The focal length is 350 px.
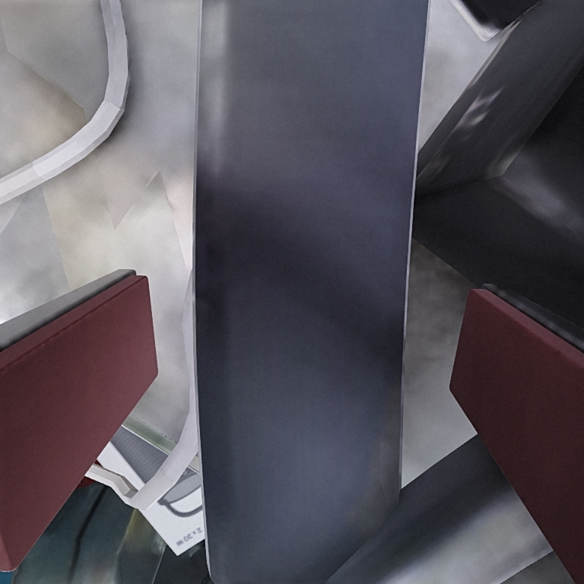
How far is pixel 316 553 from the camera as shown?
0.09 m

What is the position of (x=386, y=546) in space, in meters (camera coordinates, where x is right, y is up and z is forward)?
(0.022, -0.059, 0.081)

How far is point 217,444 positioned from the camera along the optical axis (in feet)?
0.27

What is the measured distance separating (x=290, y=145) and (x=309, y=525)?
0.286ft

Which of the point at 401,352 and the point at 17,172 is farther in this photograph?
the point at 17,172

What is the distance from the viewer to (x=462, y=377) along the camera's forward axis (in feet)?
0.23

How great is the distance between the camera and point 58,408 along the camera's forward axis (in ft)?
0.15

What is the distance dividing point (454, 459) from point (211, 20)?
0.360 ft

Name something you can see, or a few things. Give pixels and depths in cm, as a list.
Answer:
- white cord (58, 161): 12.3 cm

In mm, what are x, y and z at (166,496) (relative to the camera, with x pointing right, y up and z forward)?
(-183, -298, 511)

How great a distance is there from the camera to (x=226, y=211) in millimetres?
74

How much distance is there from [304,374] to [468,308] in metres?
0.04

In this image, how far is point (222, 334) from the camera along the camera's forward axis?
0.08 metres

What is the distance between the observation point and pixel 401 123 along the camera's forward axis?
0.07 metres

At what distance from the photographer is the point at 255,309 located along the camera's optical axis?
7.7cm

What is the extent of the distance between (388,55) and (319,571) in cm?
11.8

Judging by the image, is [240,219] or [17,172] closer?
[240,219]
